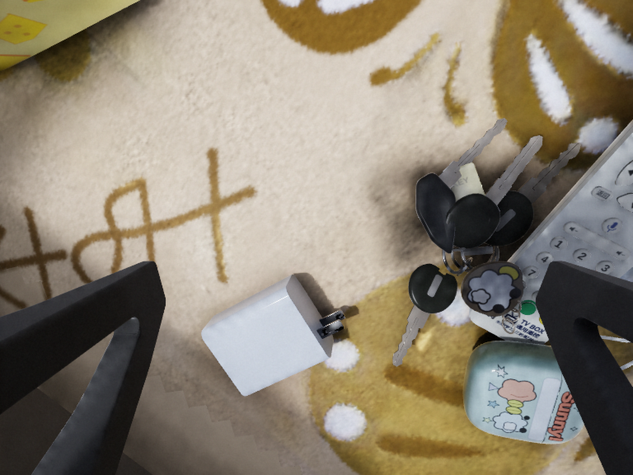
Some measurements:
Give me the range from the camera to the black-headed keys at [477, 220]. (in millimeters) Format: JSON
Answer: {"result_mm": 203}
What distance separates the white square block at [274, 350] from the camera? (in millimeters) Format: JSON
Answer: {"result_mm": 224}
Which one's nearer, the point at [588, 265] or the point at [109, 251]? Format: JSON
Answer: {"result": "point at [588, 265]"}
Give the depth of the point at [424, 73] relative to the camera. (in millimeters) Format: JSON
Answer: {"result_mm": 198}
Which is at a greater distance from the camera, the point at [551, 213] or the point at [290, 103]? Format: JSON
Answer: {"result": "point at [290, 103]"}
How far away from the viewer does the point at [74, 71] sit? (in millimeters) Format: JSON
Answer: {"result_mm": 240}
Please report the distance between the lens and the point at [302, 368]. (in millimeters) Format: JSON
Answer: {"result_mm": 225}
Measure how far the point at [109, 251] and the point at [74, 71] are from each other. (in millimeters) Format: JSON
Answer: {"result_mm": 117}
